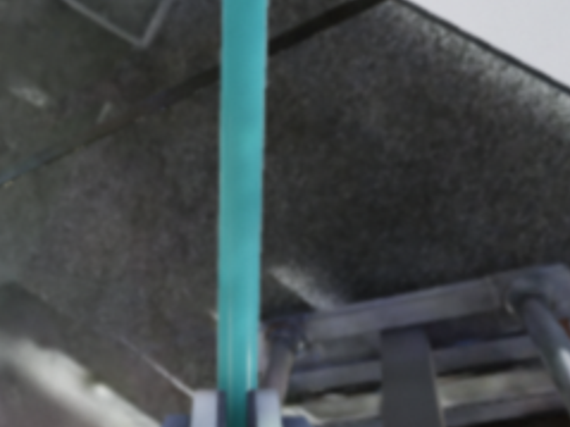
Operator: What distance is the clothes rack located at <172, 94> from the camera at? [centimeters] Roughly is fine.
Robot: 92
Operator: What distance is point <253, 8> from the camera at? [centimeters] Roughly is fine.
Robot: 9
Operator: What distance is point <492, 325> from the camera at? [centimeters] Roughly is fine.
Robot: 107
